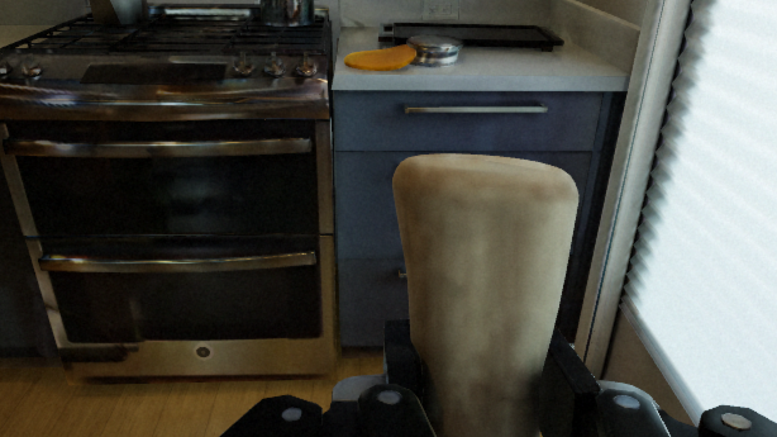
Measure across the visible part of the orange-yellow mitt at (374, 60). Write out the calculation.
True span ≈ 17.1 cm
Edges: (345, 65), (416, 54)
Span in pixels = √((416 − 345)² + (65 − 54)²) = 72 px
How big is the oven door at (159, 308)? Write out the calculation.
True span ≈ 74.0 cm
Edges: (47, 310), (335, 305)
Span in pixels = √((335 − 47)² + (310 − 305)²) = 288 px
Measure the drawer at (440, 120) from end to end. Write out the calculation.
True span ≈ 63.7 cm
Edges: (335, 120), (597, 120)
Span in pixels = 597 − 335 = 262 px
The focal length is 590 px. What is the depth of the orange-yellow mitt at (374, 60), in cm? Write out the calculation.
Depth = focal length × true span / span in pixels = 590 × 17.1 / 72 = 140.1 cm
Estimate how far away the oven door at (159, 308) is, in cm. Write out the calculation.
Depth = focal length × true span / span in pixels = 590 × 74.0 / 288 = 151.6 cm
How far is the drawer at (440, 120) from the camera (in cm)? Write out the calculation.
Depth = focal length × true span / span in pixels = 590 × 63.7 / 262 = 143.4 cm
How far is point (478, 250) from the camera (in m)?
0.122
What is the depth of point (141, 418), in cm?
161.4
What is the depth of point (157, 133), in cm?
132.9
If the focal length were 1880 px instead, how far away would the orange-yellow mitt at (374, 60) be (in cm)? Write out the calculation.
Depth = focal length × true span / span in pixels = 1880 × 17.1 / 72 = 446.5 cm
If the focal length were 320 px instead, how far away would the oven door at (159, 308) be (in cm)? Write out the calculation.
Depth = focal length × true span / span in pixels = 320 × 74.0 / 288 = 82.2 cm
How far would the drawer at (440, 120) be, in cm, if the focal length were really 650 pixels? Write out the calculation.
Depth = focal length × true span / span in pixels = 650 × 63.7 / 262 = 158.0 cm
